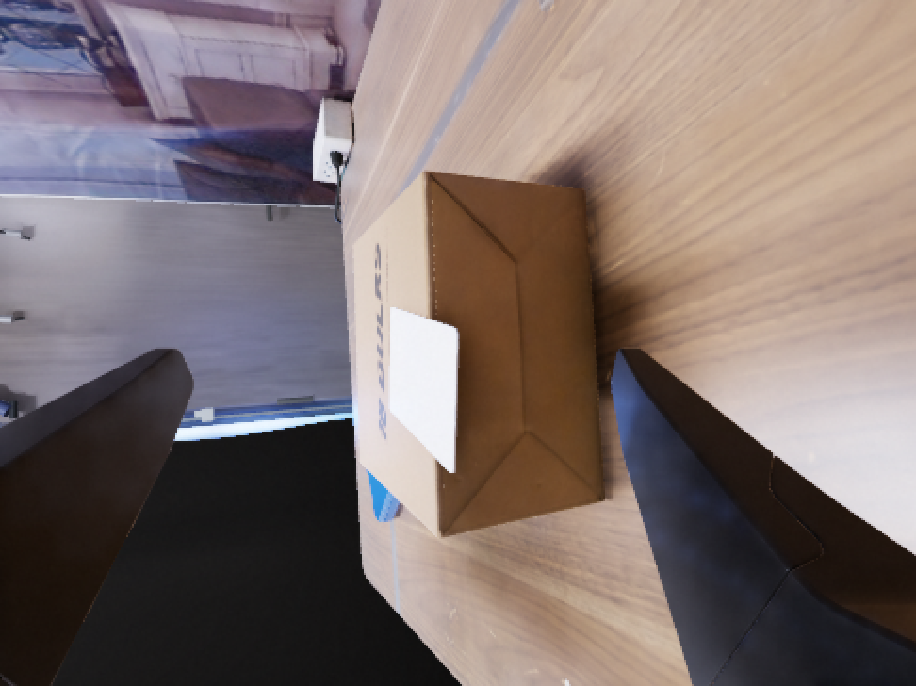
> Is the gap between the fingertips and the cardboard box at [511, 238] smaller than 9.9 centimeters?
no
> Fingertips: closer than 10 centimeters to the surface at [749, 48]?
no
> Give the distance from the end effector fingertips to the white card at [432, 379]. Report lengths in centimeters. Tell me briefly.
Around 9.4 centimeters to the white card at [432, 379].
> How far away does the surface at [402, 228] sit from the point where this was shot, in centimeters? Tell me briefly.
Estimated at 23.1 centimeters.
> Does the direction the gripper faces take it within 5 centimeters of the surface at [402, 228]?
yes
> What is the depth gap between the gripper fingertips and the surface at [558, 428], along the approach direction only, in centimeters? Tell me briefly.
Estimated 7.8 centimeters.
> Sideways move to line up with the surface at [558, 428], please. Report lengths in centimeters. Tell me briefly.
My estimate is 5.2 centimeters right.
